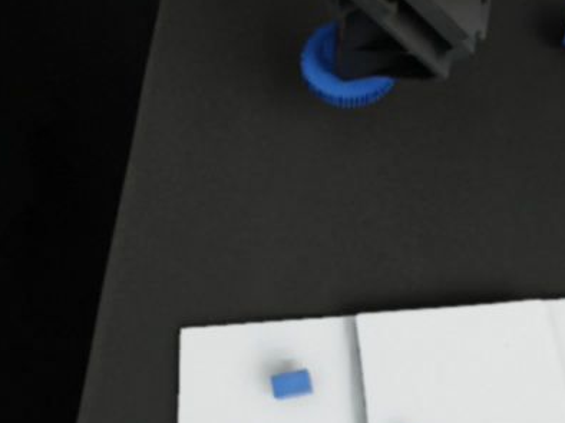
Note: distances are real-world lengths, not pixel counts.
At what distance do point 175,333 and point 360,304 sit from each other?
4.75 inches

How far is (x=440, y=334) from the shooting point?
33.8cm

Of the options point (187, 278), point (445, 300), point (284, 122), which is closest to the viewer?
point (445, 300)

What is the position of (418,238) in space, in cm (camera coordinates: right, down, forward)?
(8.7, 1.7, 38.2)

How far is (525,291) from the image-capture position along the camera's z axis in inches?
14.18

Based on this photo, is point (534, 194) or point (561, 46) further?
point (561, 46)

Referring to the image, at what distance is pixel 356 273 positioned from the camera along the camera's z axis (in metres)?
0.379

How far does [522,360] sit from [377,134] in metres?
0.173

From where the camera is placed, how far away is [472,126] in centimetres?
40.5

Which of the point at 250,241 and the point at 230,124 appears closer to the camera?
the point at 250,241

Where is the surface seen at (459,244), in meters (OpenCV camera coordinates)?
(0.112, 0.021, 0.377)

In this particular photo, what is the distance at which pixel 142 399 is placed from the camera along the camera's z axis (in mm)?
369

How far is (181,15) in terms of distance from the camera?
482 mm

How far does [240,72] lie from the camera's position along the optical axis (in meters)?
0.451

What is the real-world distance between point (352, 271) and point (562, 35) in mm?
231

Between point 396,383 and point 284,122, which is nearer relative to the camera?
point 396,383

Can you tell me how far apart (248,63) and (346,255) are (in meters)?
0.174

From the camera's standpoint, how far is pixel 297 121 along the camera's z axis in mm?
428

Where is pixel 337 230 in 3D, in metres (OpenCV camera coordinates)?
(0.037, 0.012, 0.392)

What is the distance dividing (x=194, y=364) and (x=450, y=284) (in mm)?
167

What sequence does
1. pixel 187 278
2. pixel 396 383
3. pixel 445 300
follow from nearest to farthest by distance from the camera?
pixel 396 383
pixel 445 300
pixel 187 278

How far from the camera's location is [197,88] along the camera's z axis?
45.2 centimetres

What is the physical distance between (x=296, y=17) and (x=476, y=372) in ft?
0.963
